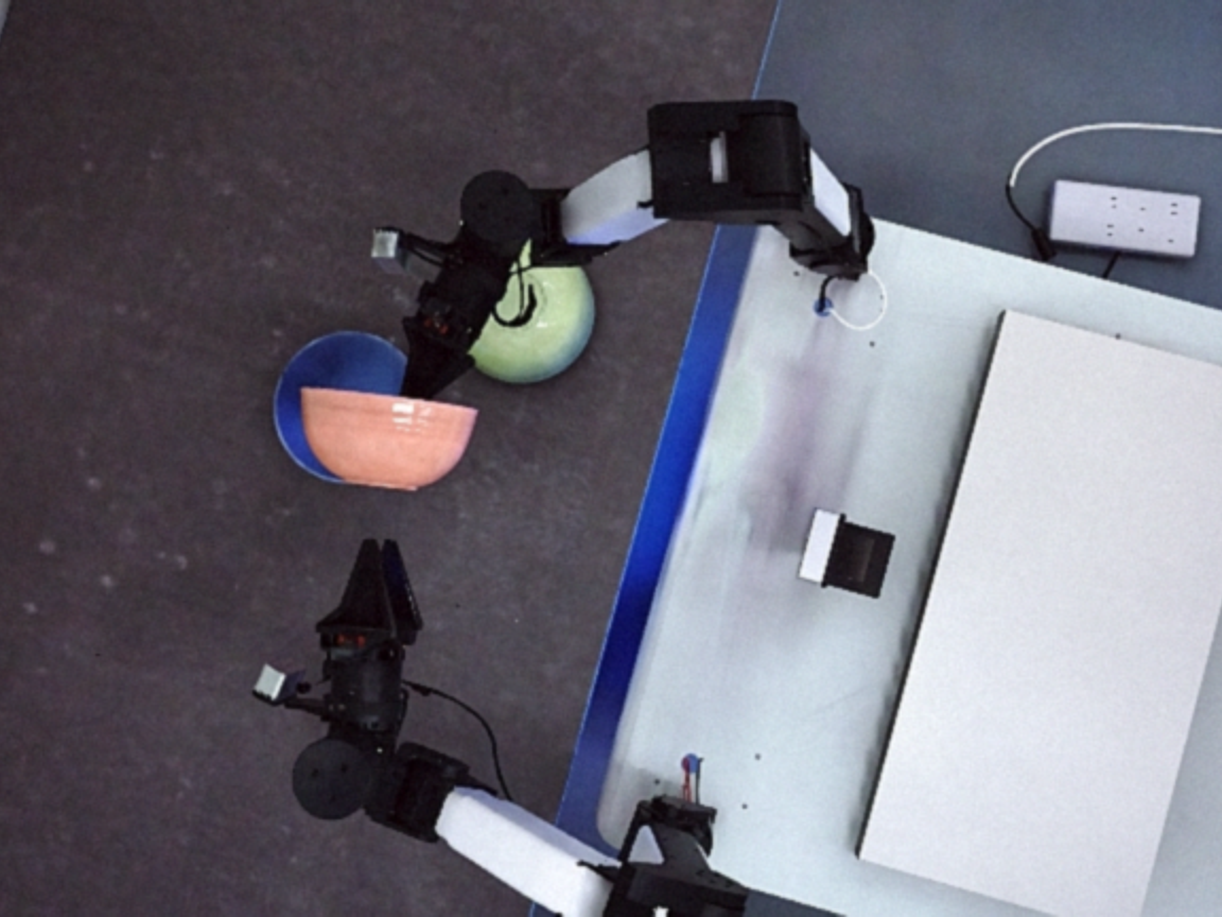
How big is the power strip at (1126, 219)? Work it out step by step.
True size: about 21.8 cm
Edges: (1048, 210), (1196, 228)
Size in pixels = sqrt((1196 - 1048)^2 + (228 - 210)^2) = 149 px
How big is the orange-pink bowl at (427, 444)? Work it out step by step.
True size: about 13.1 cm
Edges: (303, 431), (464, 449)
Size in pixels = sqrt((464 - 303)^2 + (449 - 431)^2) = 162 px
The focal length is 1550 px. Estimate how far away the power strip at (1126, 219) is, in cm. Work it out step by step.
Depth = focal length * true size / size in pixels = 1550 * 21.8 / 149 = 226.8 cm
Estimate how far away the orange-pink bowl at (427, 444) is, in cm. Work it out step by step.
Depth = focal length * true size / size in pixels = 1550 * 13.1 / 162 = 125.3 cm
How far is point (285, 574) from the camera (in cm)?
157.4
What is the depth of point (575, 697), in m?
1.560
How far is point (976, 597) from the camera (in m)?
1.515
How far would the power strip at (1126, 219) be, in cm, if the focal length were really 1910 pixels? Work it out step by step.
Depth = focal length * true size / size in pixels = 1910 * 21.8 / 149 = 279.4 cm
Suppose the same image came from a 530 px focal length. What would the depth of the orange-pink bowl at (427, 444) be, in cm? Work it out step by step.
Depth = focal length * true size / size in pixels = 530 * 13.1 / 162 = 42.9 cm
